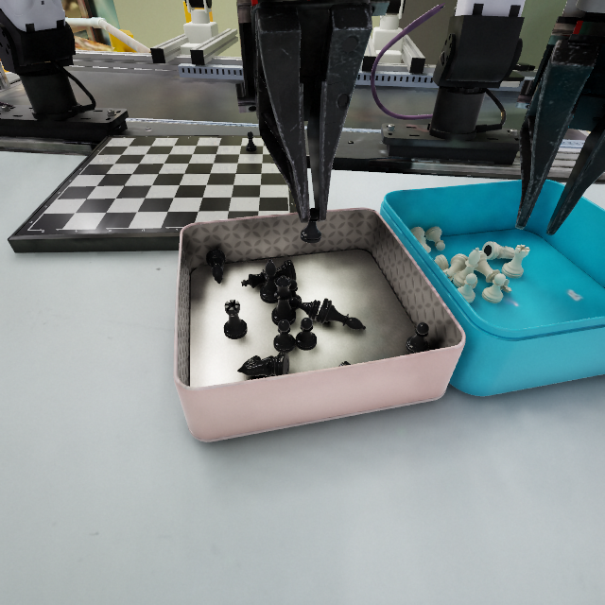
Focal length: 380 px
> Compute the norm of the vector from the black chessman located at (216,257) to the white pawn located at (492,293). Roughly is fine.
Around 24 centimetres.
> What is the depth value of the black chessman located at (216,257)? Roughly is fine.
Around 33 centimetres.
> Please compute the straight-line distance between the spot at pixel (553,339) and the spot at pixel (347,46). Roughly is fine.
Around 20 centimetres.
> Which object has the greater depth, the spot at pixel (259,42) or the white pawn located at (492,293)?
The white pawn located at (492,293).
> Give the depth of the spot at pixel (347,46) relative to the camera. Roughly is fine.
Around 20 centimetres.
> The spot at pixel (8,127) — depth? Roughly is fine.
Around 59 centimetres.
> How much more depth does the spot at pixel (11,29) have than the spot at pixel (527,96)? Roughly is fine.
Around 20 centimetres.
